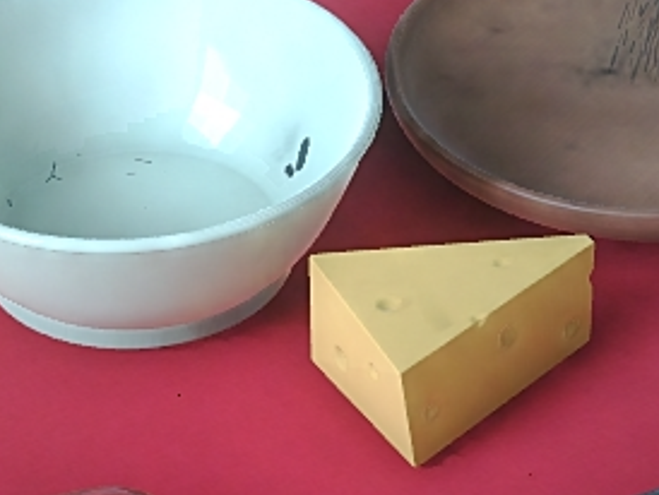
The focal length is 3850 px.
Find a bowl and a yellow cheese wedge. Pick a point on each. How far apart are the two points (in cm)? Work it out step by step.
Bowl: pixel (114, 181), depth ≈ 102.8 cm
Yellow cheese wedge: pixel (503, 315), depth ≈ 93.8 cm
Offset across the image ≈ 10.2 cm
Depth offset = 102.8 - 93.8 = 9.0 cm
Distance = sqrt(offset across the image^2 + depth offset^2) = sqrt(10.2^2 + 9.0^2) = 13.6 cm
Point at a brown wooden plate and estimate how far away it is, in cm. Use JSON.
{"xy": [568, 54], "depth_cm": 106.9}
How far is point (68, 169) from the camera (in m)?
1.033
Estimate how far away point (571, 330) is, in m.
0.965
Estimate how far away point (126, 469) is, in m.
0.942
